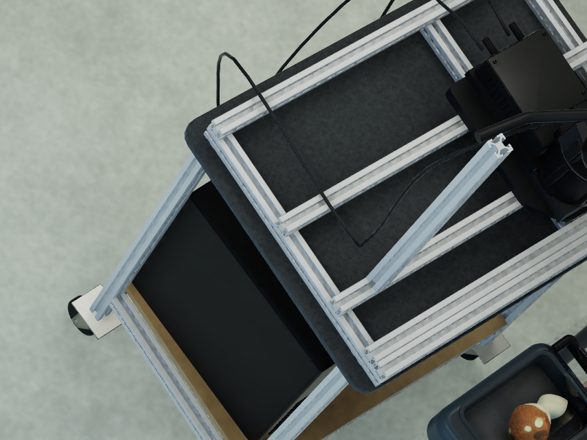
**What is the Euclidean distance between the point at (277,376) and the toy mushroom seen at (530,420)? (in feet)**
about 1.5 ft

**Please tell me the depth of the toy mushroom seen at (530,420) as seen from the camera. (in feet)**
about 9.7 ft

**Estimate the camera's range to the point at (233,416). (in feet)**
about 11.4 ft

